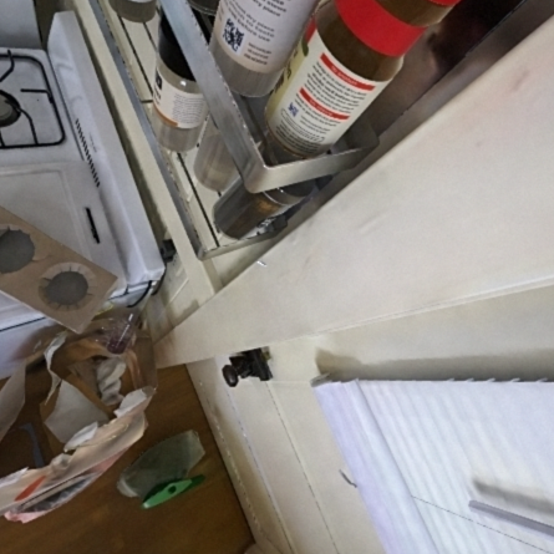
1. At what distance from the camera does the spice bottle @ <324, 66> appear? (Unit: mm) Leave out the unit.
139
2. I'm trying to figure out if the brown cardboard box @ <57, 296> or the crumpled tissue @ <110, 371> is closer to the camera. Which?
brown cardboard box
3. What distance is the spot at <44, 265> from the camera at? (Unit: mm) Leave out the unit.
555
